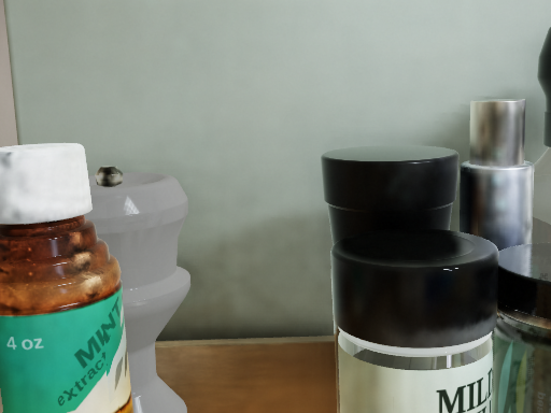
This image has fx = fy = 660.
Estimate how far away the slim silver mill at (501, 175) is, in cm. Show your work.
Real span ≈ 2.5 cm
Edge pixels: (459, 175), (533, 175)
Span in the image = 533 - 459 = 74 px
Distance from the camera = focal length * real span / span in the image = 660 * 2.5 / 74 = 22.3 cm
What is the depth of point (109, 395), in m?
0.20
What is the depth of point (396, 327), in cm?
18.0
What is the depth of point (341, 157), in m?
0.24
